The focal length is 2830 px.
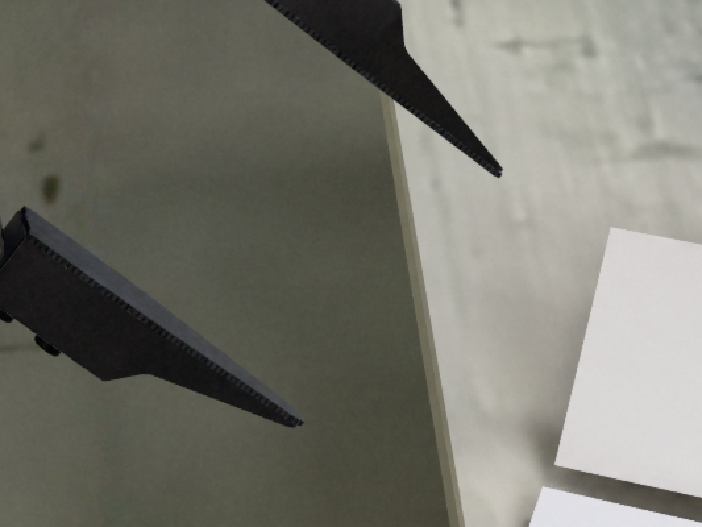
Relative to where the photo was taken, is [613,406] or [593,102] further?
[593,102]

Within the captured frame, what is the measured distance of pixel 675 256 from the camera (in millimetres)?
568

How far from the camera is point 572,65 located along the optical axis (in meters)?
0.66

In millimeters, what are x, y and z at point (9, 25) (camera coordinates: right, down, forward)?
(-243, -169, 2016)

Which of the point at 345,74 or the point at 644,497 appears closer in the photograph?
the point at 644,497

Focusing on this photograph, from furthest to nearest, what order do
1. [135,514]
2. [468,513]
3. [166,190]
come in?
[166,190]
[135,514]
[468,513]

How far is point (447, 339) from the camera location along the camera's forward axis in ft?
1.96

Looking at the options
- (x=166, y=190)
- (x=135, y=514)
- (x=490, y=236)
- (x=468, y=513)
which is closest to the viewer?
(x=468, y=513)

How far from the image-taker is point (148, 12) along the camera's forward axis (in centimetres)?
202.2

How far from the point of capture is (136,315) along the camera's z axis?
0.47 m

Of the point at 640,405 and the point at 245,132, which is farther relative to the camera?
the point at 245,132

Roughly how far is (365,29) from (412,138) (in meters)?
0.18

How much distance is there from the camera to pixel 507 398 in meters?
0.58

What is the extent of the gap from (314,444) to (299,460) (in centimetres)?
1.5

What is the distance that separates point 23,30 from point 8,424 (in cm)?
37.7

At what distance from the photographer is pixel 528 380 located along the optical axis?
0.59 meters

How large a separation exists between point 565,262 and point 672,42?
0.256ft

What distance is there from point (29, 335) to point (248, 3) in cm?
35.1

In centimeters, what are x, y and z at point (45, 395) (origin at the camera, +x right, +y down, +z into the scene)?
(-19.0, 8.2, 176.0)

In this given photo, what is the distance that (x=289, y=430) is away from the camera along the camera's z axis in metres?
1.74

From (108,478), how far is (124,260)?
188mm

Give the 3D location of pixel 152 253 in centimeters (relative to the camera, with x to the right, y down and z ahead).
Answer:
(-13.0, -0.6, 184.7)

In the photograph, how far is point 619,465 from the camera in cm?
56.3
